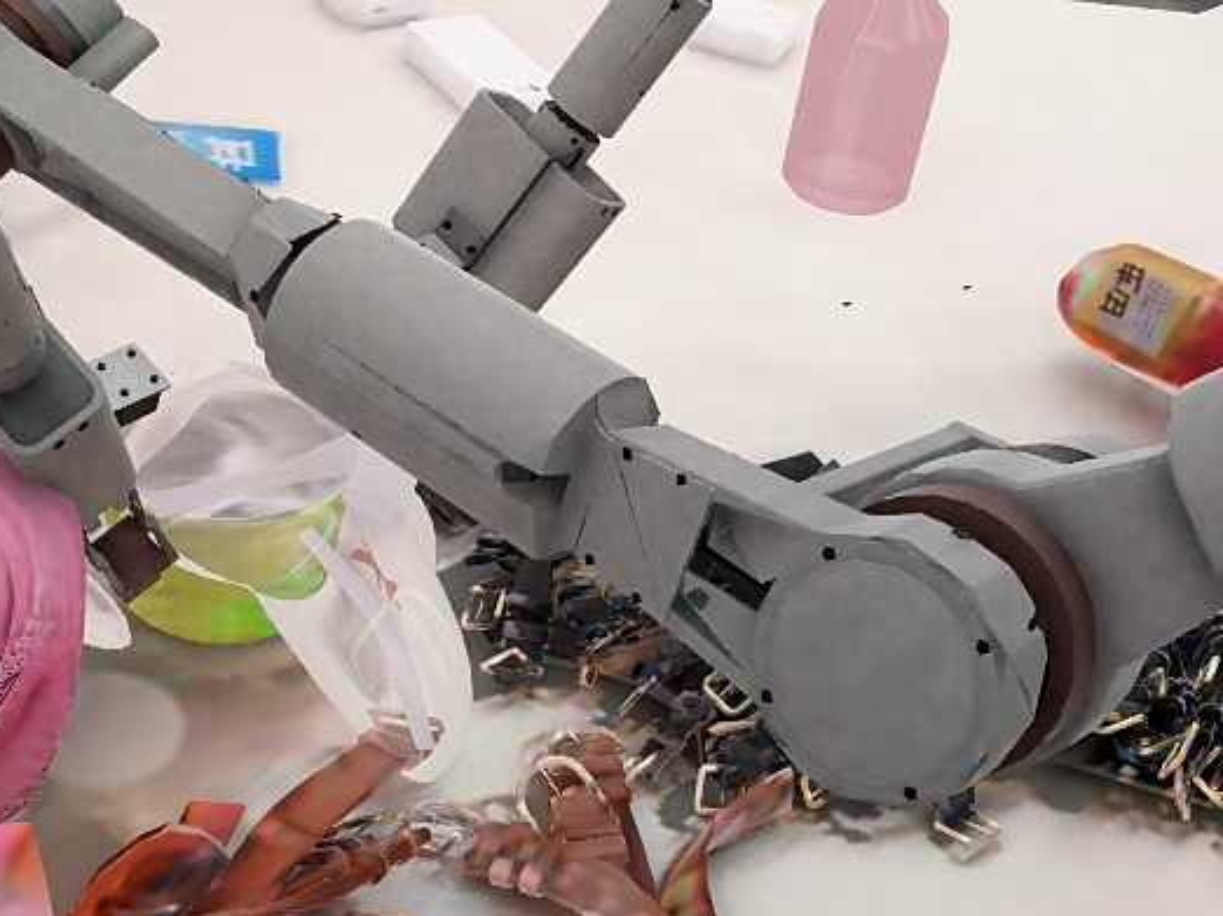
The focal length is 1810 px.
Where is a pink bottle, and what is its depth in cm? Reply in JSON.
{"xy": [889, 64], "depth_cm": 125.4}
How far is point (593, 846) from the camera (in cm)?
78.4
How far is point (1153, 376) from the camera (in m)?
1.118
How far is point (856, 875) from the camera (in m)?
0.828
